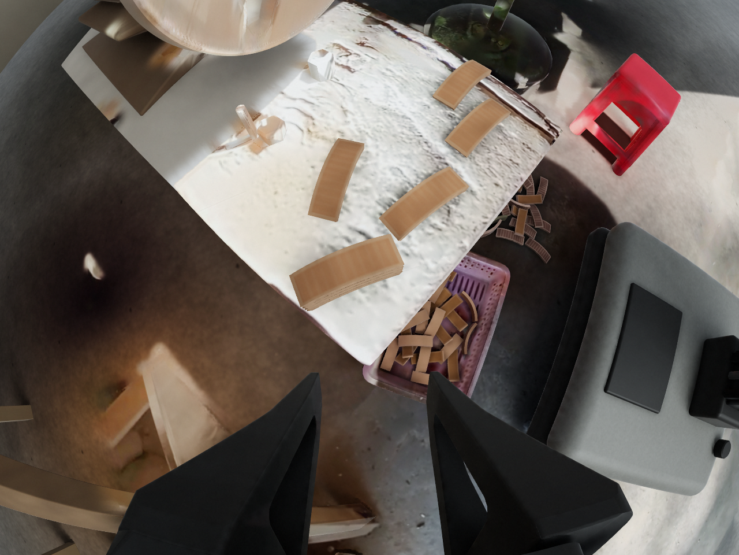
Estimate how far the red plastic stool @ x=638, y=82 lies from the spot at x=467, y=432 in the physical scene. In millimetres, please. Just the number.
902
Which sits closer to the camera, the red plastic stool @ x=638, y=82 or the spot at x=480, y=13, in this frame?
red plastic stool @ x=638, y=82
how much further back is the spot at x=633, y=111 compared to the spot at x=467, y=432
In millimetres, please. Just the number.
513
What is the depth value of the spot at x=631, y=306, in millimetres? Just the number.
479
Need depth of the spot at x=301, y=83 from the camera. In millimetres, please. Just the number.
273
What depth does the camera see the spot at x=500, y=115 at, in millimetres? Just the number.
244
